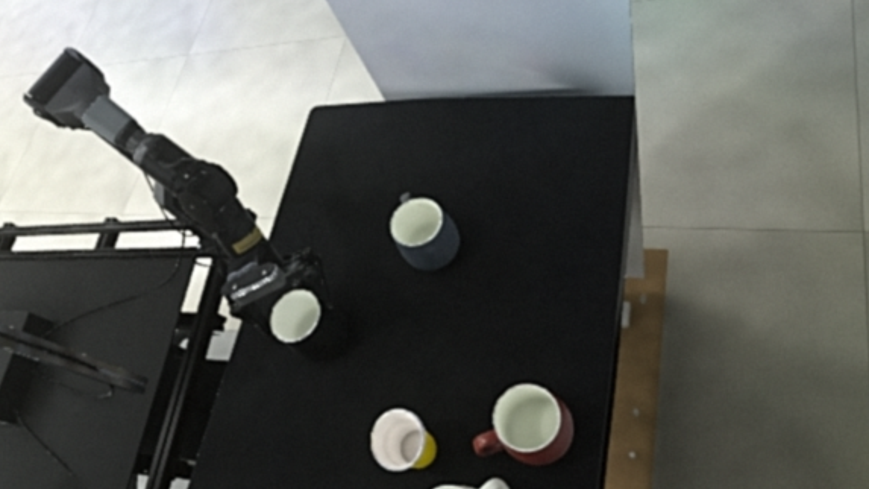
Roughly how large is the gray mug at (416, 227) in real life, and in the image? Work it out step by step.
True size: about 11.0 cm
Edges: (398, 209), (450, 261)
Apparent size = sqrt((450 - 398)^2 + (261 - 209)^2) = 74 px
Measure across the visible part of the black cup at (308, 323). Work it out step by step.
True size: about 12.4 cm
Edges: (279, 299), (341, 350)
Apparent size = sqrt((341 - 279)^2 + (350 - 299)^2) = 80 px
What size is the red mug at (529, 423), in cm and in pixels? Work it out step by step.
True size: about 9.6 cm
Edges: (493, 417), (573, 432)
Apparent size = sqrt((573 - 493)^2 + (432 - 417)^2) = 81 px
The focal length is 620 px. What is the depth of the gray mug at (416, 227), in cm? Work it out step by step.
Distance = focal length * true size / apparent size = 620 * 11.0 / 74 = 92.2 cm
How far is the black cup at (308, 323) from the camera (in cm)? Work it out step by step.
Distance = focal length * true size / apparent size = 620 * 12.4 / 80 = 96.1 cm
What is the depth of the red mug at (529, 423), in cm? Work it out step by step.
Distance = focal length * true size / apparent size = 620 * 9.6 / 81 = 73.5 cm
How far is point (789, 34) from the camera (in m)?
1.72
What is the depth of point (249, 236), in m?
0.84
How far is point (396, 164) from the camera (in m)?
1.08
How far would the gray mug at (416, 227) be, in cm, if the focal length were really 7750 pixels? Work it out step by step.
Distance = focal length * true size / apparent size = 7750 * 11.0 / 74 = 1152.0 cm
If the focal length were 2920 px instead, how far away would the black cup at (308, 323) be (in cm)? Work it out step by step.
Distance = focal length * true size / apparent size = 2920 * 12.4 / 80 = 452.6 cm
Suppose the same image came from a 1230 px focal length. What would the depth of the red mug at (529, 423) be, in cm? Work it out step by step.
Distance = focal length * true size / apparent size = 1230 * 9.6 / 81 = 145.8 cm
